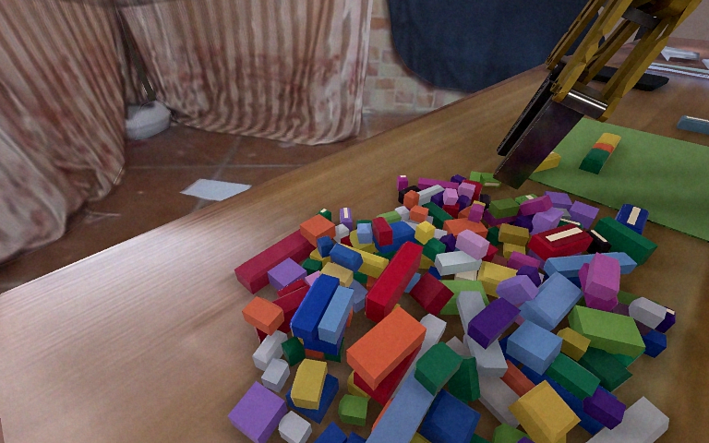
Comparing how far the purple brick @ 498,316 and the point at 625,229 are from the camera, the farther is the point at 625,229.
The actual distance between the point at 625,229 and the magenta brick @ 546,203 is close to 2 inches.
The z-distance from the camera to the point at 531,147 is 9 inches.
